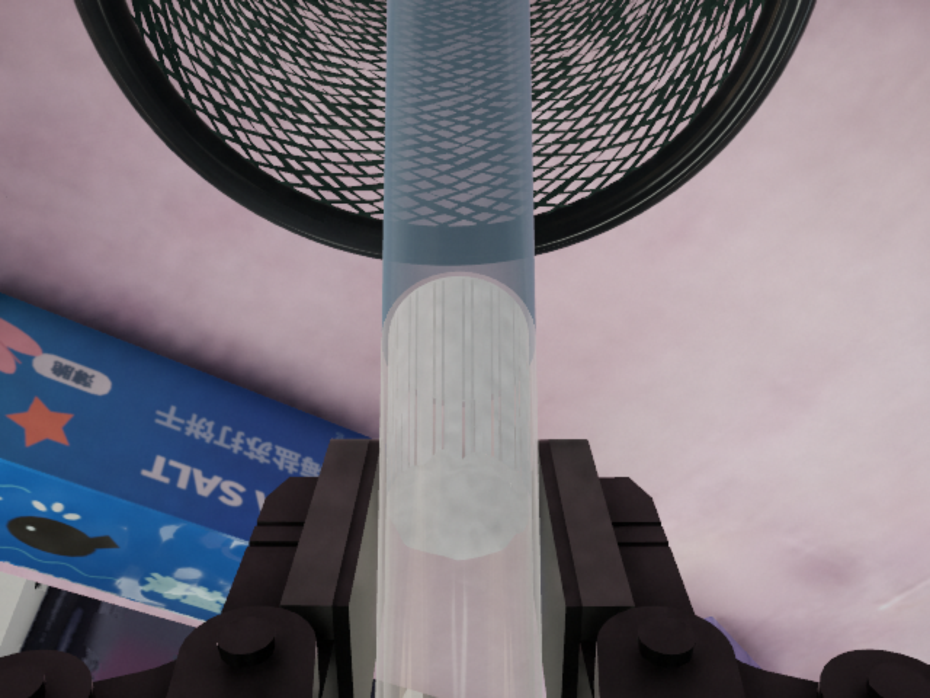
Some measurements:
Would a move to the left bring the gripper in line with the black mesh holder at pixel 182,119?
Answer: yep
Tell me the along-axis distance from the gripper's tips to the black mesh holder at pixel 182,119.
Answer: roughly 2.3 cm
